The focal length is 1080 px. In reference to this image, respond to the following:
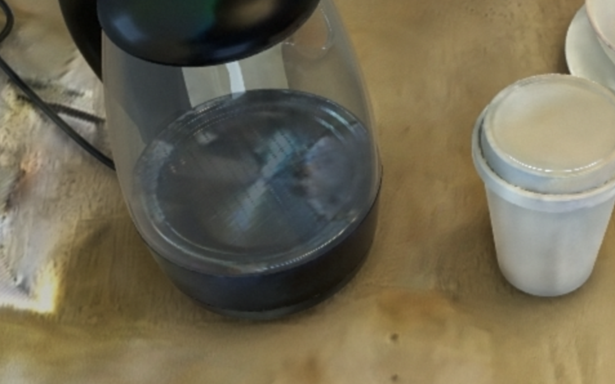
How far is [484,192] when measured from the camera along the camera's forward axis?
27.80 inches

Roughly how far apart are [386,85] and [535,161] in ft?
0.787

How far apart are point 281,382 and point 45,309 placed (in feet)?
0.539

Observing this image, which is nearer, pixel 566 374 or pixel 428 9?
pixel 566 374

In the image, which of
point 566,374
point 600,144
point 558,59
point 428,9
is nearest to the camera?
point 600,144

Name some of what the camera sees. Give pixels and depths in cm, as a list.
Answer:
- glass electric kettle [283,77]: 53.7 cm

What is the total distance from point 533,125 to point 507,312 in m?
0.126

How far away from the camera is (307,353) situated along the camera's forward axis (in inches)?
25.21

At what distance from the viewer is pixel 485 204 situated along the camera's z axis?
0.700m

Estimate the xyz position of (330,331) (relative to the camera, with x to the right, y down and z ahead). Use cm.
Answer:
(1.4, 8.5, 64.9)

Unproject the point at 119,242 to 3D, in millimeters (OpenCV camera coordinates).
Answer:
(-123, 34, 716)

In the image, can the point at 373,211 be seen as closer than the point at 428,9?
Yes

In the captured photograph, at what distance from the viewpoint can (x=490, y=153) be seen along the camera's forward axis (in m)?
0.573

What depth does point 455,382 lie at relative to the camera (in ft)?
2.017

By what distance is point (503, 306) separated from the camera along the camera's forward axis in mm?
645

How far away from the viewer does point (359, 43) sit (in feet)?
2.684

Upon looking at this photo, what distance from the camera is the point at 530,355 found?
62.0 cm

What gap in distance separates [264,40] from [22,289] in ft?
0.908
